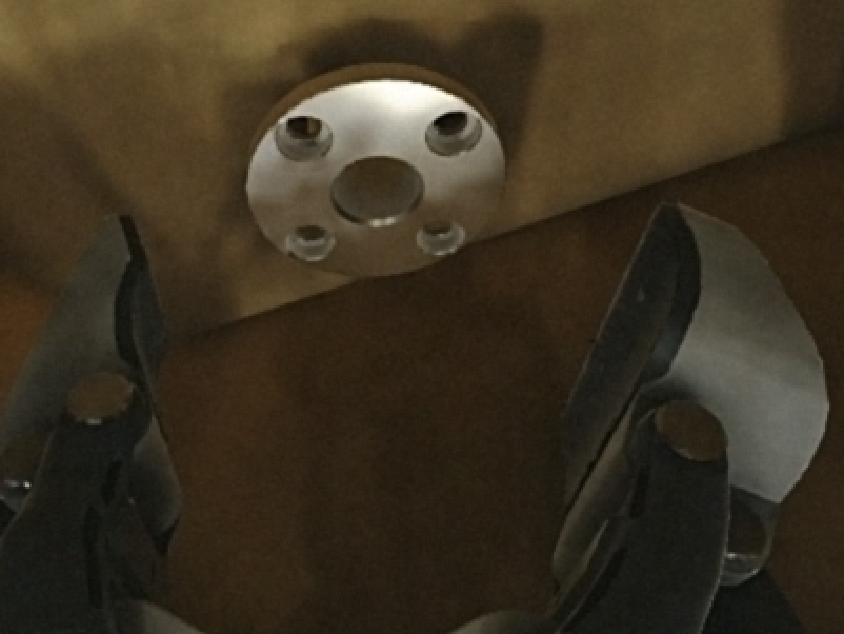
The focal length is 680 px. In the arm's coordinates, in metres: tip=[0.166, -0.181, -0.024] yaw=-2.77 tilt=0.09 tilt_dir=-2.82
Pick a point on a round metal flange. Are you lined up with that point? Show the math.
Round metal flange: pixel (363, 201)
Going straight down, the gripper lands at: (375, 104)
Gap right in the image ≈ -0.004 m
Gap up in the image ≈ -0.011 m
Image right, in the arm's axes = (cos(yaw), sin(yaw)) = (cos(-2.77), sin(-2.77)) = (-0.932, -0.363)
Image up, in the arm's axes = (-sin(yaw), cos(yaw)) = (0.363, -0.932)
Move = gap right × image right + gap up × image up = -0.004 × (-0.932, -0.363) + (-0.011) × (0.363, -0.932) = (0.000, 0.012) m
Goal = tip + move = (0.166, -0.181) + (0.000, 0.012) = (0.166, -0.169) m
Distance to move = √(0.000² + 0.012²) = 0.012 m
Lined up (within 0.02 m)? 0.012 < 0.02, so yes
